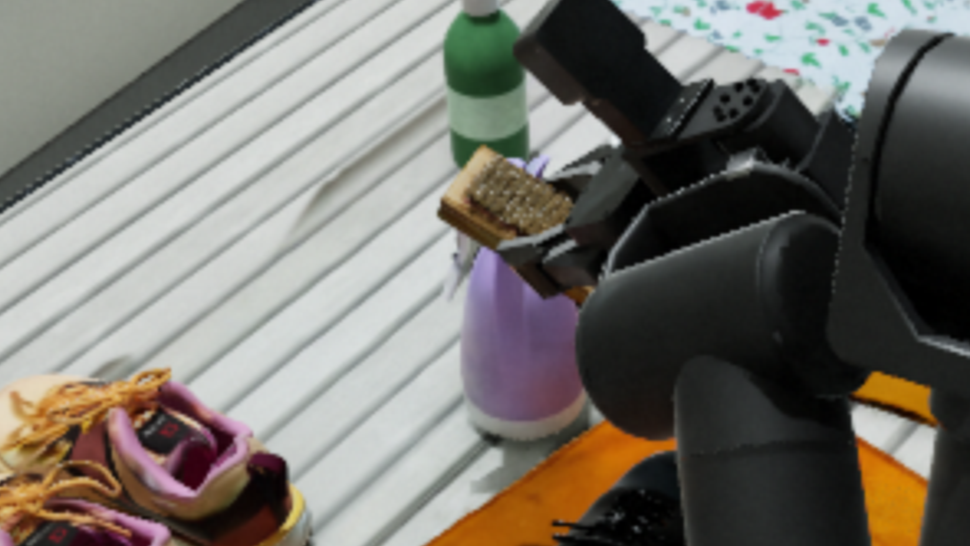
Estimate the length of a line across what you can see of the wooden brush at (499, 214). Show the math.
Actual size ≈ 4.6 cm
Opposite edges: (483, 242), (525, 171)
Size in the image = √((525 − 483)² + (242 − 171)²) = 82 px
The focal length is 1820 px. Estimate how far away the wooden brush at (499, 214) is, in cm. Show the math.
Depth = focal length × actual size / size in the image = 1820 × 4.6 / 82 = 102.1 cm
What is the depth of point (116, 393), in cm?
112.7
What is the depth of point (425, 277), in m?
1.348
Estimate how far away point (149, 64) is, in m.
2.827
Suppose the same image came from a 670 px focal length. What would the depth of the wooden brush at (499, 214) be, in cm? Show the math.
Depth = focal length × actual size / size in the image = 670 × 4.6 / 82 = 37.6 cm
